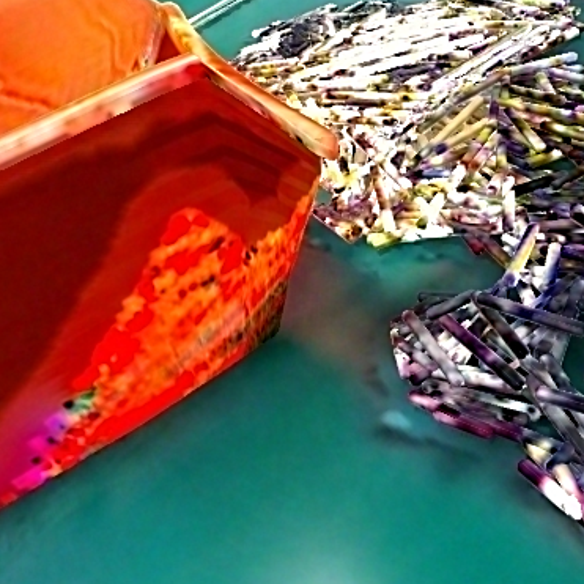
Seen from the camera, of point (433, 145) and the small dark bar at (488, 358) the further one is point (433, 145).
Along the camera's viewing axis, the orange container at (32, 273) is 4.2 inches out.
Point (362, 48) is at a depth of 8.4 inches.
The camera's distance to point (240, 191) comes out to 4.6 inches.
Measured point to point, the orange container at (32, 273) and the small dark bar at (488, 358) are 3.0 inches apart.
Between point (421, 526) and point (216, 13), the one that comes first in depth is point (421, 526).
Depth-wise, of point (391, 205) and point (103, 540), the nearer is point (103, 540).
